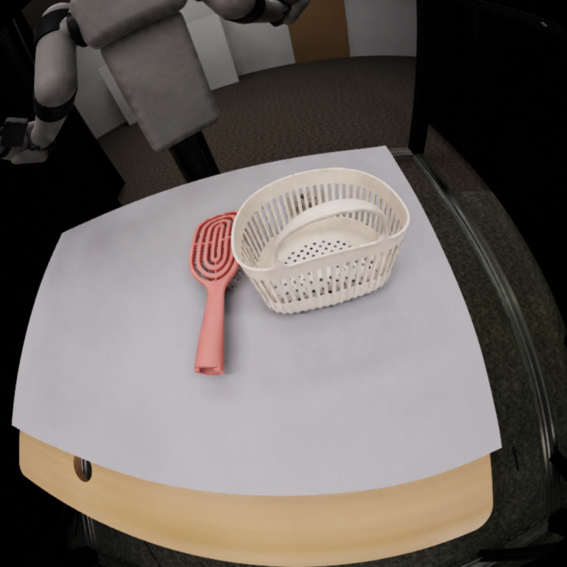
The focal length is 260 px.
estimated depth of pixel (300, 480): 0.201 metres
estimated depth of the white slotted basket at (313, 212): 0.151 metres
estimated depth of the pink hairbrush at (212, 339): 0.255 metres
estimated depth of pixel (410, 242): 0.310 metres
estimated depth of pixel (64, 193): 1.219 metres
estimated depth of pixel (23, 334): 0.857 metres
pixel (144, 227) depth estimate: 0.429 metres
